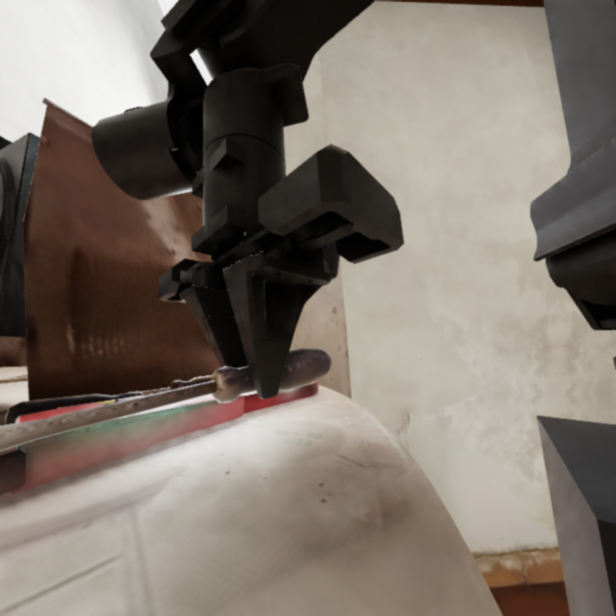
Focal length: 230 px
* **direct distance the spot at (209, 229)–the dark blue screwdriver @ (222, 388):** 0.091 m.
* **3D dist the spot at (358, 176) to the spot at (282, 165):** 0.095 m.
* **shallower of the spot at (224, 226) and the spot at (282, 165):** The spot at (224, 226).
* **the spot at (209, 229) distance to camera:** 0.137 m.
